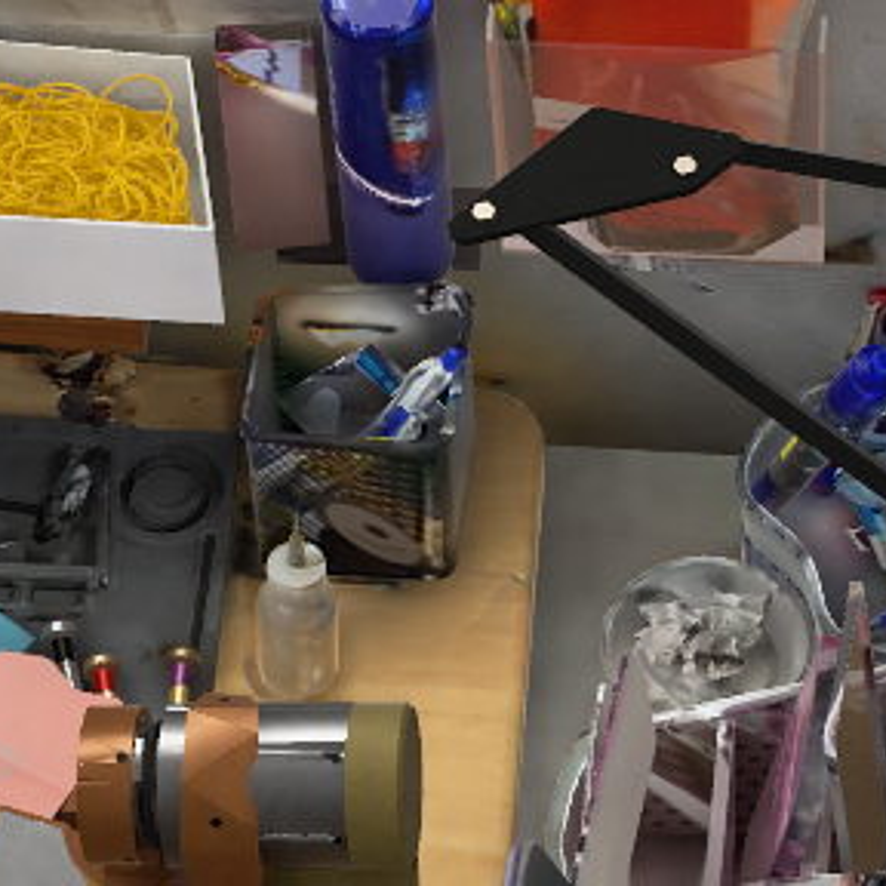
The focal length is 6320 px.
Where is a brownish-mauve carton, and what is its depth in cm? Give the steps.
Position in the image: (287, 170)
Opposite edges: (225, 139), (319, 130)
Size in pixels = √((319 - 225)² + (139 - 130)²) = 94 px
Real size ≈ 3.4 cm
Depth = focal length × real size / size in pixels = 6320 × 3.4 / 94 = 228.6 cm
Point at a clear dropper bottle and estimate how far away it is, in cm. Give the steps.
Position in the image: (306, 672)
Opposite edges: (259, 641), (338, 637)
Size in pixels = √((338 - 259)² + (641 - 637)²) = 79 px
Real size ≈ 2.9 cm
Depth = focal length × real size / size in pixels = 6320 × 2.9 / 79 = 232.0 cm
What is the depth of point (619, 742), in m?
2.194
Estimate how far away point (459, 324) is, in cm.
230.5
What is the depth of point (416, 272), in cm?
230.2
